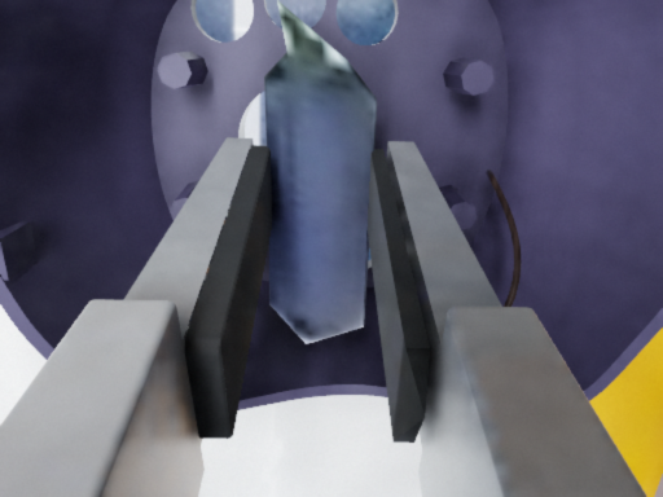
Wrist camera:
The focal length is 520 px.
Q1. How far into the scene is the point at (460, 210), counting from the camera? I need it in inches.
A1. 3.7

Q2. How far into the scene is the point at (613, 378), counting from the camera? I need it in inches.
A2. 3.1

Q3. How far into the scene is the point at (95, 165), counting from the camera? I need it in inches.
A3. 3.6

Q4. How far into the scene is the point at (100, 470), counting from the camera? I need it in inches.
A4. 1.1

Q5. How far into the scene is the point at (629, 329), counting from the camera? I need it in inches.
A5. 3.1

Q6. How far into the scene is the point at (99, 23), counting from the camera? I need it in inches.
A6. 3.3

